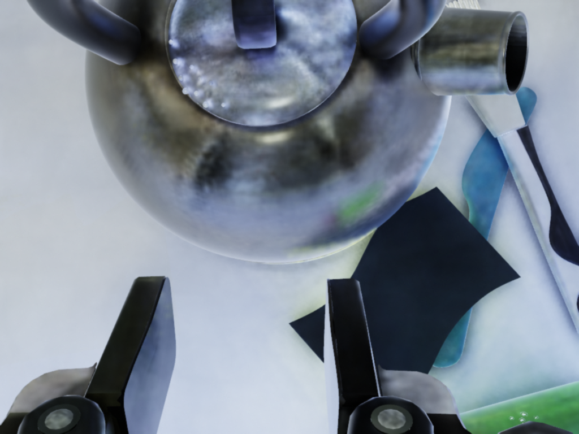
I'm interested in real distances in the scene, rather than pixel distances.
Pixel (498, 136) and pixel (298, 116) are 0.172 meters apart.
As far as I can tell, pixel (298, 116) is 0.245 meters from the camera.
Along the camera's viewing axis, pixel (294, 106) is 0.243 meters out.
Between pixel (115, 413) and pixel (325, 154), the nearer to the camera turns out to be pixel (115, 413).
